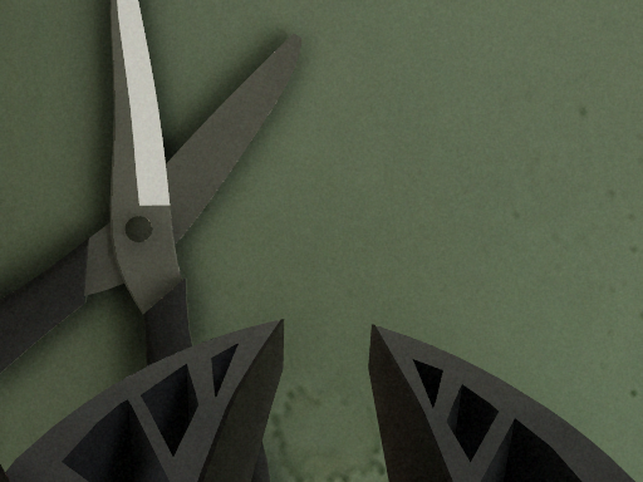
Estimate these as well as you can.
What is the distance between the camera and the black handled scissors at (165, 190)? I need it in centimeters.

18.2 centimeters

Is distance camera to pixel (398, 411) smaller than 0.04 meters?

no

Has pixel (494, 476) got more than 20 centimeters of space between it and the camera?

no

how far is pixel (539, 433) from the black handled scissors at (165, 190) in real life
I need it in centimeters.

13.6 centimeters

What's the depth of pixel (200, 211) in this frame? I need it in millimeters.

184 millimeters

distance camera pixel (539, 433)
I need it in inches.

3.0 inches

